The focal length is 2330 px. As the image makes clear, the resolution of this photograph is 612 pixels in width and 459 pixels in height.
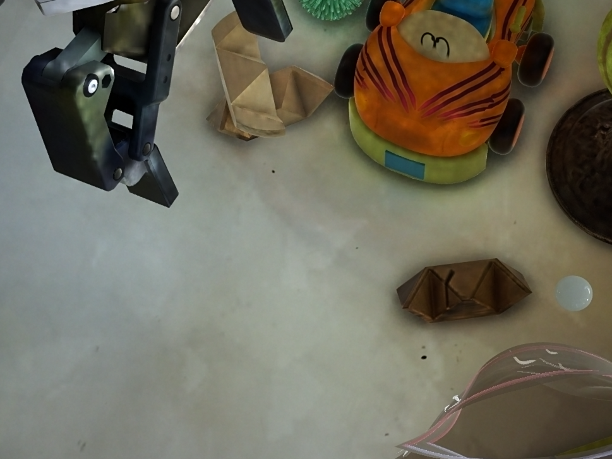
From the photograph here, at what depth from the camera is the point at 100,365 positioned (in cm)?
115.3

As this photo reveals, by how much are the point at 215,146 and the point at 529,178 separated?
6.42 inches

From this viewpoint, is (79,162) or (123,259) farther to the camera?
(123,259)

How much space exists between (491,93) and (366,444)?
18.5 cm

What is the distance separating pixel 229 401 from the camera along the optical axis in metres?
1.14

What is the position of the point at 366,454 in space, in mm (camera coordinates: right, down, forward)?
(29, 109, 1131)

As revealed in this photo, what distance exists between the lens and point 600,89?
121.7cm

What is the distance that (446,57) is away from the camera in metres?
1.16

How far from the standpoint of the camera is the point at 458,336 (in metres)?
1.16

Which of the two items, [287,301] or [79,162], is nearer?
[79,162]

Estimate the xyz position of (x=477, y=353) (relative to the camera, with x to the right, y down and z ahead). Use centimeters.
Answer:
(8.5, 6.1, 115.4)

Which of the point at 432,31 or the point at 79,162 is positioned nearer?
the point at 79,162

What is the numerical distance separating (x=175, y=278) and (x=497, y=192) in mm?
171

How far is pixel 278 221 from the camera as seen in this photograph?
1.19 meters

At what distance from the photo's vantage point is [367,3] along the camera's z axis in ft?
4.09

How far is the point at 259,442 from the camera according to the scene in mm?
1134

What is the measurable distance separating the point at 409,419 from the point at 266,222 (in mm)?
129
